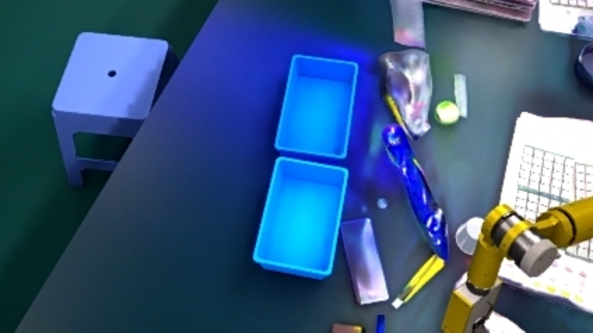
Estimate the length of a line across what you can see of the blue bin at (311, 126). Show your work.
Physical size ≈ 16.5 cm
Edge pixels: (282, 105), (350, 115)
Apparent size = sqrt((350 - 282)^2 + (115 - 105)^2) = 69 px
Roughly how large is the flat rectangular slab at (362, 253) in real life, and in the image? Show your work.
Physical size ≈ 18.0 cm
Edge pixels: (355, 219), (372, 302)
Apparent size = sqrt((372 - 355)^2 + (302 - 219)^2) = 85 px
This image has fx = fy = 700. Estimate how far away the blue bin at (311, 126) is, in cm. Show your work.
Depth = focal length * physical size / apparent size = 700 * 16.5 / 69 = 167.4 cm
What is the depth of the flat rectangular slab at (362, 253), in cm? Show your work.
Depth = focal length * physical size / apparent size = 700 * 18.0 / 85 = 148.2 cm
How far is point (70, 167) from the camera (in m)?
2.326
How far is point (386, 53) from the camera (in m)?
1.812
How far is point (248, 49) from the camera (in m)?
1.826
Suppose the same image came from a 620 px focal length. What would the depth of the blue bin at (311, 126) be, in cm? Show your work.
Depth = focal length * physical size / apparent size = 620 * 16.5 / 69 = 148.3 cm
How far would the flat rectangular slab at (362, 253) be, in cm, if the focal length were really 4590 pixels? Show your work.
Depth = focal length * physical size / apparent size = 4590 * 18.0 / 85 = 972.0 cm
